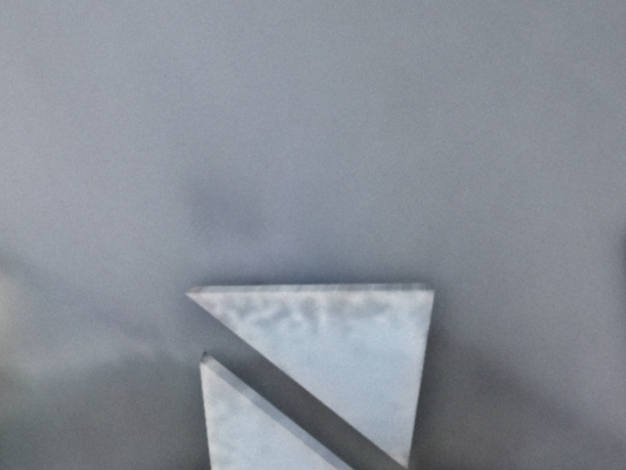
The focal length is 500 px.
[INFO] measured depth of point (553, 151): 6.8 cm
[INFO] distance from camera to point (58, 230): 7.0 cm
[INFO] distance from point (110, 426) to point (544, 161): 7.7 cm
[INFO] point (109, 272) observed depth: 7.2 cm
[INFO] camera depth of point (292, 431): 7.8 cm
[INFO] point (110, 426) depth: 8.1 cm
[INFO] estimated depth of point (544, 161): 6.8 cm
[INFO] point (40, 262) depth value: 7.1 cm
